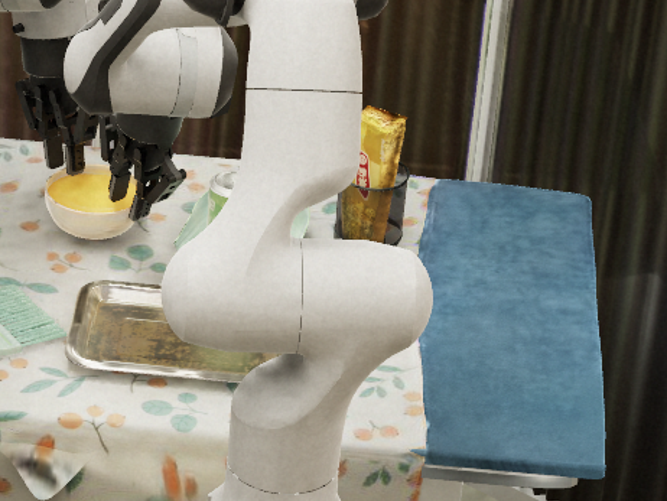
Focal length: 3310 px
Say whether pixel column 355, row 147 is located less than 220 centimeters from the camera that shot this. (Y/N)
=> N.
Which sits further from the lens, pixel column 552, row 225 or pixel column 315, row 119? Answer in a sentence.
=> That's pixel column 552, row 225.
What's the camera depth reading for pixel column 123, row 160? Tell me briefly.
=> About 378 centimeters.
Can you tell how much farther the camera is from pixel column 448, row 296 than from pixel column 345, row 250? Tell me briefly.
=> Estimated 69 centimeters.
